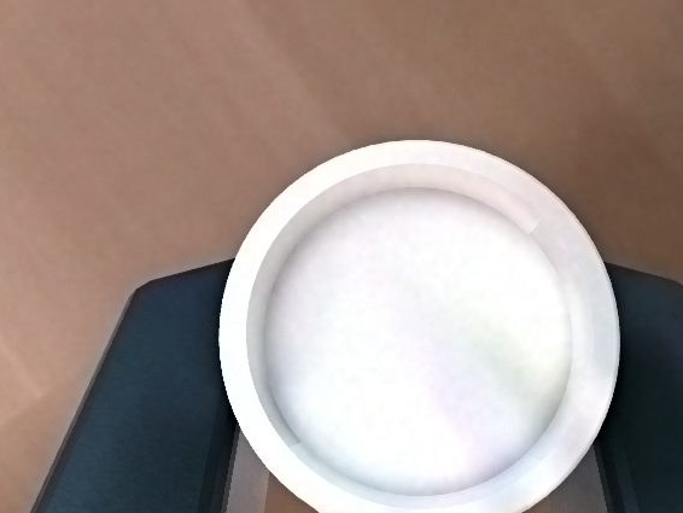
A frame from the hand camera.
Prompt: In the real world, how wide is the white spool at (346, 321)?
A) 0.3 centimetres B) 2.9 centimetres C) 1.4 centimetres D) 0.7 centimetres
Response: B

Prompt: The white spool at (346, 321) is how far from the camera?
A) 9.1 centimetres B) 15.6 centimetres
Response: A

